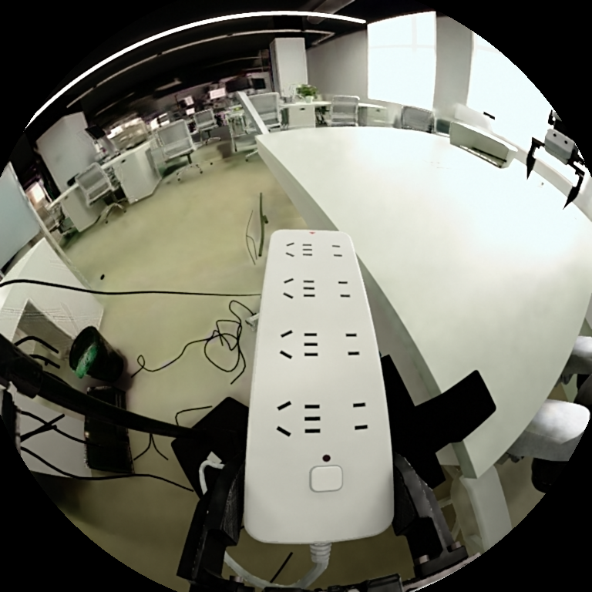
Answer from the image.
(1) So is the black bin located at (99, 355) further from the camera than 2 m, would you say?
[1] No
[2] Yes
Solution: [1] No
(2) How far back from the lens is the white power strip located at (303, 359)?
[1] 0.233 m
[2] 0.110 m
[3] 0.052 m
[4] 0.025 m
Solution: [2] 0.110 m
(3) How much distance separates the camera from point (109, 421)?
[1] 0.149 m
[2] 0.250 m
Solution: [2] 0.250 m
